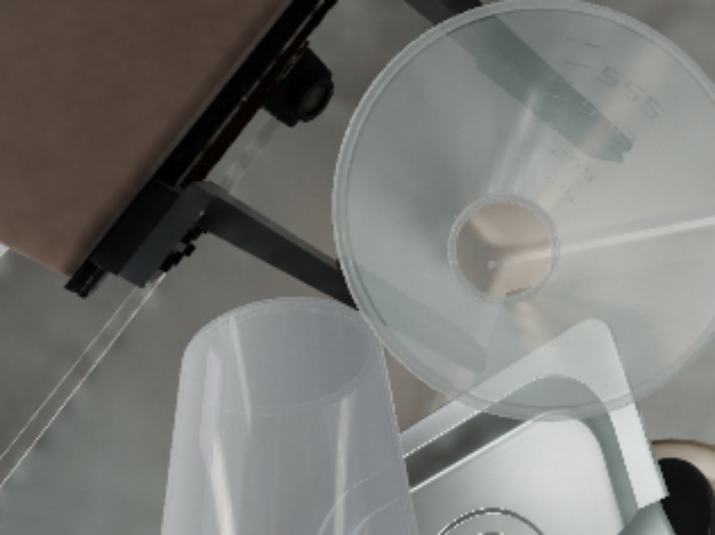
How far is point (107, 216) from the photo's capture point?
185 millimetres

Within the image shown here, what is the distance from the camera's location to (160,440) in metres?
0.306

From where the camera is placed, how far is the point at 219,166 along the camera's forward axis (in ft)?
1.170

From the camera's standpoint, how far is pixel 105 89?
0.179m

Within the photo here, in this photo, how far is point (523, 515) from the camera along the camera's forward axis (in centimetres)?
23.8

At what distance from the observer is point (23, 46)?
0.178 metres

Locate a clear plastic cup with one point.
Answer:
(495, 234)

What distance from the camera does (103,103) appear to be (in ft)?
0.590
